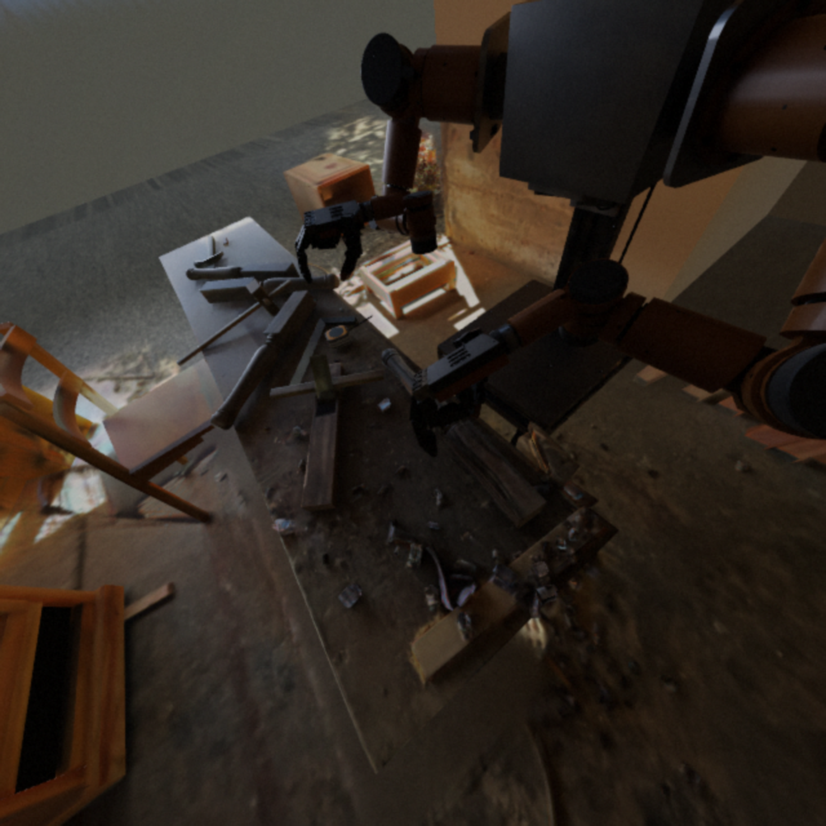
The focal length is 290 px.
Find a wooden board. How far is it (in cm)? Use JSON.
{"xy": [488, 609], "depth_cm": 44.9}
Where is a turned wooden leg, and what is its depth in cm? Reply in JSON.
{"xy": [510, 503], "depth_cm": 48.6}
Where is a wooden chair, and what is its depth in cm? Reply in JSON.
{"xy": [155, 418], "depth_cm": 115.9}
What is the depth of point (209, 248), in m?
1.37
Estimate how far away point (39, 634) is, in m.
0.96
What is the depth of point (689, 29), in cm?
42.0
